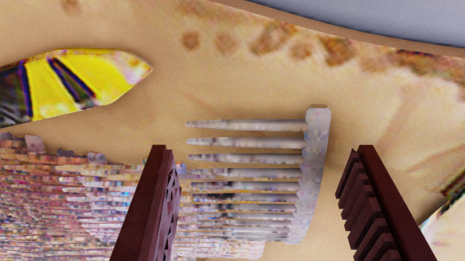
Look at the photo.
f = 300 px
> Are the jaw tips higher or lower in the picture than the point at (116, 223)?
higher
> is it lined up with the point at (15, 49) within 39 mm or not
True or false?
false
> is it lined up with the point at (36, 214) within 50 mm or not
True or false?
false
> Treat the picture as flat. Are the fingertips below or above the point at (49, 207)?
above
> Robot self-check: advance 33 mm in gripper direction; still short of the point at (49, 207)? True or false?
false
